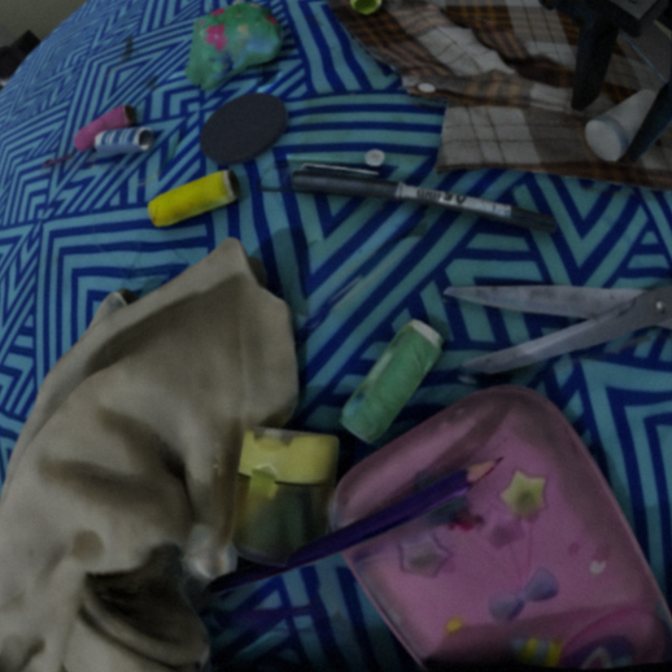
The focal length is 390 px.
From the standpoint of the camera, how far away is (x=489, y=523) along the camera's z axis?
0.391 ft

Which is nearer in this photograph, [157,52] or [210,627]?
[210,627]

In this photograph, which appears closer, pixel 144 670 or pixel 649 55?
pixel 144 670

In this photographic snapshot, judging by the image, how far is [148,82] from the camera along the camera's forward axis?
0.925 ft

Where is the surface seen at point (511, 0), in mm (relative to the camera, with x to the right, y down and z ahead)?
(144, -281, 214)

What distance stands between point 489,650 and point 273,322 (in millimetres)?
170

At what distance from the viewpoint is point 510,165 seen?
0.624ft

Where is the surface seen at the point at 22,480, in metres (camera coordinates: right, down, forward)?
(-0.146, 0.066, 0.130)

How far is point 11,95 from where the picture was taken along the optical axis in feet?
1.281

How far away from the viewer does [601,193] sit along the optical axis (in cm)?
18.0

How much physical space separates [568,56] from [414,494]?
0.999 feet

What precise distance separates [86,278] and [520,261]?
0.282 meters

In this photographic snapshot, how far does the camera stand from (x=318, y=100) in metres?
0.231

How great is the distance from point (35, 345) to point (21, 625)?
0.677 ft

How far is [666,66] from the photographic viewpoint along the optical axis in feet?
3.183

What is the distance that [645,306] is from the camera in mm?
158

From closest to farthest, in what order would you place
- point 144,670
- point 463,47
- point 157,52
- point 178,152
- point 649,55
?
point 144,670 → point 463,47 → point 178,152 → point 157,52 → point 649,55
